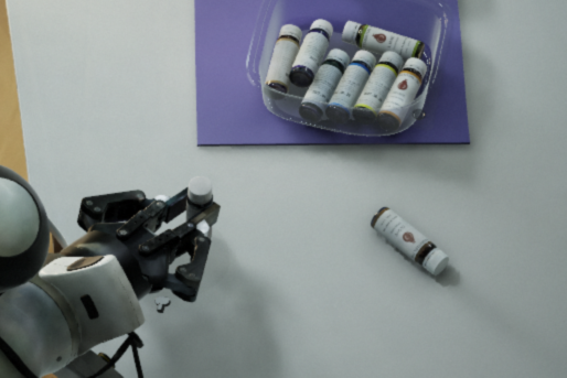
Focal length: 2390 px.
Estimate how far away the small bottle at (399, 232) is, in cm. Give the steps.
Actual size ≈ 6.2 cm
Opposite edges: (375, 213), (426, 254)
Apparent size = √((426 - 375)² + (254 - 213)²) = 65 px
Distance from the camera = focal length · actual size / apparent size = 2390 · 6.2 / 65 = 228.0 cm
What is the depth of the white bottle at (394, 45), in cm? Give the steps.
Actual size ≈ 6.6 cm
Opposite edges: (357, 34), (422, 54)
Apparent size = √((422 - 357)² + (54 - 34)²) = 68 px
Distance from the camera = focal length · actual size / apparent size = 2390 · 6.6 / 68 = 232.0 cm
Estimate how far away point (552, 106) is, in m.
2.28
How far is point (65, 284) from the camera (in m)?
1.94
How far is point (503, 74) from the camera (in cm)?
230.5
